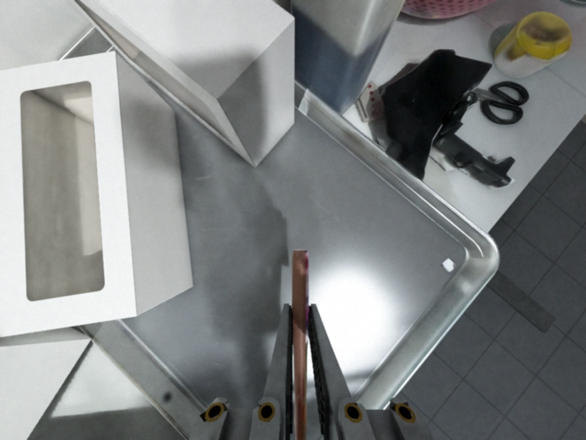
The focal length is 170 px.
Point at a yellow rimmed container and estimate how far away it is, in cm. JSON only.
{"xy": [524, 50], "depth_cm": 22.5}
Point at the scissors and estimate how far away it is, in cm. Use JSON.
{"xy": [498, 95], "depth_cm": 24.7}
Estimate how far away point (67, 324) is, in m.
0.147
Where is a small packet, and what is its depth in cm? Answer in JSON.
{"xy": [365, 102], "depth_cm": 24.7}
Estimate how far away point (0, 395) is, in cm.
14.7
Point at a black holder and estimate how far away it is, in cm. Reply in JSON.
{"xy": [406, 103], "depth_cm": 21.4}
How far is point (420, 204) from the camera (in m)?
0.223
